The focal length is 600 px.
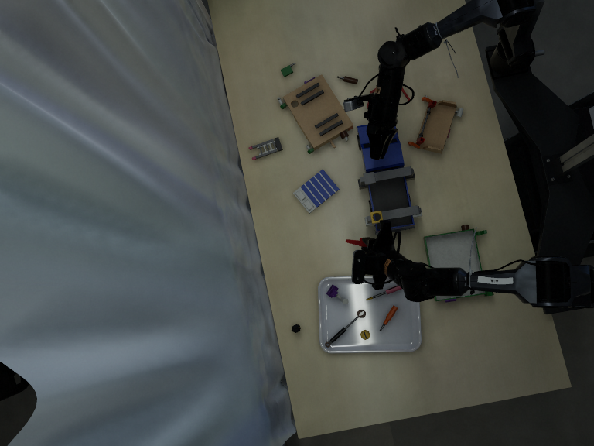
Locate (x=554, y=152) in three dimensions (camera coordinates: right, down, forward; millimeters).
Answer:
(661, -179, 1539)

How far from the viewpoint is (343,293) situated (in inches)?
62.36

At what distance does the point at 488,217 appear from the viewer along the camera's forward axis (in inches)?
61.89

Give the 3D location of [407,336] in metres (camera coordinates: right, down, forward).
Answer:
(0.285, 0.293, 1.552)

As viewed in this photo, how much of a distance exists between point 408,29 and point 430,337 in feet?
2.747

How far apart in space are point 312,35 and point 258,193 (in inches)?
18.63

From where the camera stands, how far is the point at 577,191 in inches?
59.93

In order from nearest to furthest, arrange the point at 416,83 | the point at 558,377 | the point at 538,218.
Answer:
the point at 558,377 → the point at 416,83 → the point at 538,218

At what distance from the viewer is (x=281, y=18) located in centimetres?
170.4

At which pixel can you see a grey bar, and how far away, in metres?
[389, 216], 1.488 metres

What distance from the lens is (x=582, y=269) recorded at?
1323 millimetres

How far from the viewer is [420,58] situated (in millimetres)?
1645

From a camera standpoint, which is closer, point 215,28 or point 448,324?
point 448,324

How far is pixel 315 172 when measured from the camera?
64.44 inches

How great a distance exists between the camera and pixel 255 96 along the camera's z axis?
1683 mm

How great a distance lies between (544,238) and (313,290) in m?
0.603

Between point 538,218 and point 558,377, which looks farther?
point 538,218

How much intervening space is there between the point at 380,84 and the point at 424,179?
0.371m
